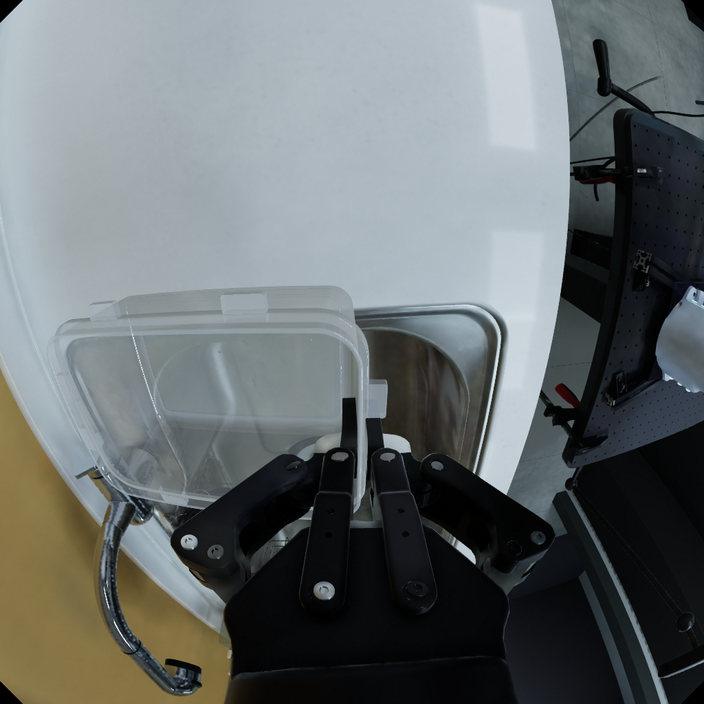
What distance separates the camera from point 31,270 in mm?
244

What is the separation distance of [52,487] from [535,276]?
0.626 m

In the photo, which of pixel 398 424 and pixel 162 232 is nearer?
pixel 162 232

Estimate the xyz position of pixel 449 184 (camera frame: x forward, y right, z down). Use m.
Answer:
(0.231, 0.077, -0.132)

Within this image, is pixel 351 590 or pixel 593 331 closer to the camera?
pixel 351 590

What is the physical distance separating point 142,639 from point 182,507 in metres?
0.297

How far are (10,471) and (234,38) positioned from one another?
0.507 metres

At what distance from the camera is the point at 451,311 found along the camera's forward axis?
0.290 metres

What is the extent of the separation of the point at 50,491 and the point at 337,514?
1.524 ft

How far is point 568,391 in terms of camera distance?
0.650 metres

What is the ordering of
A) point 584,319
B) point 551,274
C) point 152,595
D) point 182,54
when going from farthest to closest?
point 584,319
point 152,595
point 551,274
point 182,54

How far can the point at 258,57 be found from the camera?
0.179 m

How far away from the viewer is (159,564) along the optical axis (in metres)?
0.474

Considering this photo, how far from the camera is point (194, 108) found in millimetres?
195

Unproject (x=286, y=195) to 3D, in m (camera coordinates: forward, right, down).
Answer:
(0.235, -0.051, -0.121)

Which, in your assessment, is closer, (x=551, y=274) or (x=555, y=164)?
(x=555, y=164)

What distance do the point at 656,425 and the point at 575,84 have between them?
1.204m

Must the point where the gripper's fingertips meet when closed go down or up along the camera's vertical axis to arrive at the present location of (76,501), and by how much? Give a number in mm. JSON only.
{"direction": "down", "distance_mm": 186}

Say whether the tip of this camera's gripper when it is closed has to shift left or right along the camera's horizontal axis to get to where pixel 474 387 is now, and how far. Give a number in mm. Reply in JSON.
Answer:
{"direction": "right", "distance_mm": 127}

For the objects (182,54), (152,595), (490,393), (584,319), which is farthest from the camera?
(584,319)

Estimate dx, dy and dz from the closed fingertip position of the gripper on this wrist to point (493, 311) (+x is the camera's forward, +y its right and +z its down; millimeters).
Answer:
(114, 125, -69)

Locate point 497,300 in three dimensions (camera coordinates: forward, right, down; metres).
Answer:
(0.277, 0.131, -0.046)

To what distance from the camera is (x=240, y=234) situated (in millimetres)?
247

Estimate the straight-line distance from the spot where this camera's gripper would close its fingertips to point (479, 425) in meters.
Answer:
0.237

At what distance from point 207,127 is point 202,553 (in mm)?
278

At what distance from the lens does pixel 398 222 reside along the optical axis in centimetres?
24.6

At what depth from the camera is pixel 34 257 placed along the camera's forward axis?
0.238 meters
